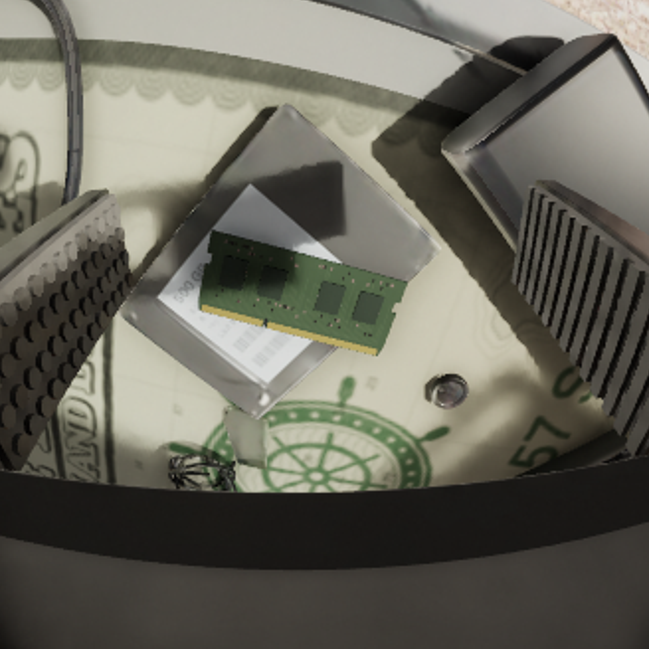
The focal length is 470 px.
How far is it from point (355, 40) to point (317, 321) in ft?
0.314

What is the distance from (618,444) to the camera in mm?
193

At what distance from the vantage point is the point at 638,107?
0.105 meters

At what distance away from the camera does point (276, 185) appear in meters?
0.143

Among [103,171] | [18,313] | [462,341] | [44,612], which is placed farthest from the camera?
[462,341]

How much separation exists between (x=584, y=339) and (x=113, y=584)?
0.234 ft

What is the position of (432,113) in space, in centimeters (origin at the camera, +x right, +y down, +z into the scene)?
(3.6, -6.9, 14.1)

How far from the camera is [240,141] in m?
0.146

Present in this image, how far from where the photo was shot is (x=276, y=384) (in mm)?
177

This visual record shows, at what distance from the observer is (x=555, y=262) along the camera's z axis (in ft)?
0.250

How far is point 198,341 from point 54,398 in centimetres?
10.8

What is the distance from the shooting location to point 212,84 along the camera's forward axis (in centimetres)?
13.7

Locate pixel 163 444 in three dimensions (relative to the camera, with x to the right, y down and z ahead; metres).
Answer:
(-0.075, 0.057, 0.207)

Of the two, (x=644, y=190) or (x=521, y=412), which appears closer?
(x=644, y=190)

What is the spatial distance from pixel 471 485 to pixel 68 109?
0.168 meters

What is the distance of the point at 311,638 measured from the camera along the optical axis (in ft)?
0.059

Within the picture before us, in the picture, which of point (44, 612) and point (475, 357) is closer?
point (44, 612)
